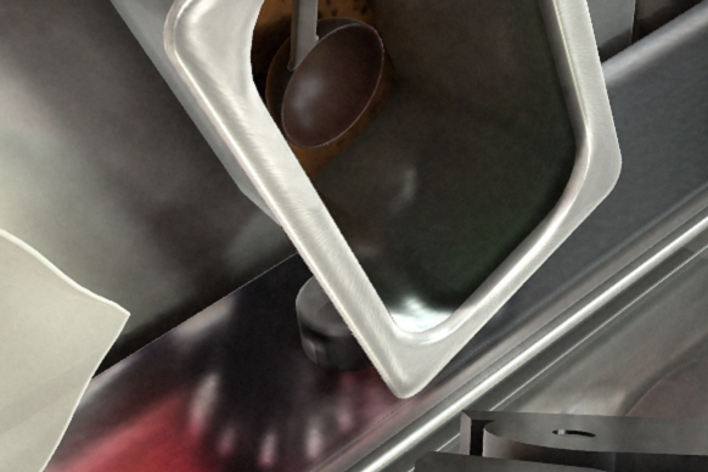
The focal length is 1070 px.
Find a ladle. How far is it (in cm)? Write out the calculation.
Location: (343, 77)
Opposite edges: (299, 148), (343, 17)
Apparent size = sqrt((343 - 299)^2 + (148 - 17)^2) = 138 px
Physical size ≈ 4.6 cm
Distance from the camera = focal length * physical size / apparent size = 1070 * 4.6 / 138 = 35.7 cm
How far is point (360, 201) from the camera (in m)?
0.386
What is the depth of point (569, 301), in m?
0.390
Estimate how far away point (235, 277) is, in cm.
42.4
